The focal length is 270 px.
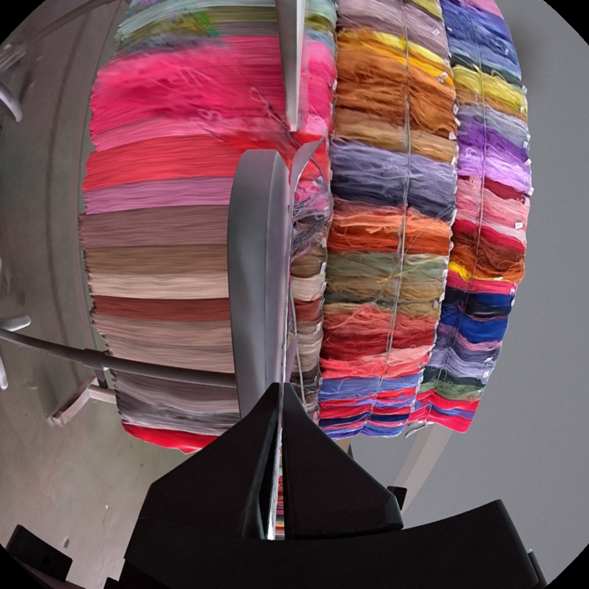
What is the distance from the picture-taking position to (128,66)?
1.105 ft

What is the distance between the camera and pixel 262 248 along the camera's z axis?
0.352 ft

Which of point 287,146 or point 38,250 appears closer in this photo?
point 287,146

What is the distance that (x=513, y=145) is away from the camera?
50.0cm

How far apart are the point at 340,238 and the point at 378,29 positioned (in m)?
0.563

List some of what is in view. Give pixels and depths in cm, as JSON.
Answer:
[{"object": "papers", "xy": [298, 169], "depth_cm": 12.1}, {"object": "thread rack", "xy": [79, 289], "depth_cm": 76.1}]

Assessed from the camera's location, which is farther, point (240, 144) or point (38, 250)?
point (38, 250)

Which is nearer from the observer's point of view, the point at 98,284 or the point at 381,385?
the point at 98,284

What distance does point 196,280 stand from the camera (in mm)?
490

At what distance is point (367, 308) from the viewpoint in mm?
598

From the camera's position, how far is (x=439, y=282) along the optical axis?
0.615 m

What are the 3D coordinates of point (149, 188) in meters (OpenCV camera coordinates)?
(-0.275, -0.200, 0.424)

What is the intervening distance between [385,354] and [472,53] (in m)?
0.955

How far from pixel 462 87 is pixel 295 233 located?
655mm

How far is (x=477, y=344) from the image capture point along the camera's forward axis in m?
0.660

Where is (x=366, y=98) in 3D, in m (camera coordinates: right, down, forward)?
(0.156, -0.427, 0.456)

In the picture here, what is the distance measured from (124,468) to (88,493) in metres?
0.364

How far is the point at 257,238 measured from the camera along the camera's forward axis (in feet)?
0.348
